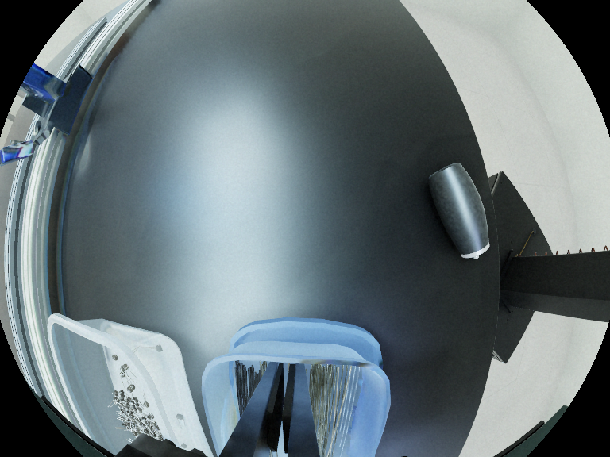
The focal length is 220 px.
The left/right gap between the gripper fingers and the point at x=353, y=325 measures 3.3 centimetres right.
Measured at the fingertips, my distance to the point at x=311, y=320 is 3.5 centimetres.
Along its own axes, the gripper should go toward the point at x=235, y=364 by 2.9 centimetres left and 0.5 centimetres up.
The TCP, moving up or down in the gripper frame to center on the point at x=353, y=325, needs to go 2.9 centimetres up.
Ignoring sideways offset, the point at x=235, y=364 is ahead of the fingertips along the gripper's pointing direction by 0.6 centimetres.
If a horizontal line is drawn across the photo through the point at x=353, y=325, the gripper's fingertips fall below it.
